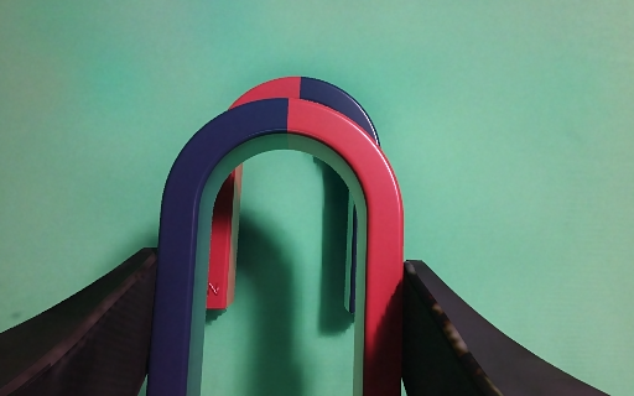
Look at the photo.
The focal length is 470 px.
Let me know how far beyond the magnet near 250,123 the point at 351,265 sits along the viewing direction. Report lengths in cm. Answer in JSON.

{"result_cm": 4}

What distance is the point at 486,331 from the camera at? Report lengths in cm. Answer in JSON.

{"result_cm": 9}

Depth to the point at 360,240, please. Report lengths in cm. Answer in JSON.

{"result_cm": 12}

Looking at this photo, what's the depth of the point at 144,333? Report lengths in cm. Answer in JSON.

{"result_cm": 11}

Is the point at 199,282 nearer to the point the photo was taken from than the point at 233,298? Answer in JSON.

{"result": true}

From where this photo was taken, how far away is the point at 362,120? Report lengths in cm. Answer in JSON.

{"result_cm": 16}

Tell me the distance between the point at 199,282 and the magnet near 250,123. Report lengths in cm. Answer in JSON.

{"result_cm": 4}

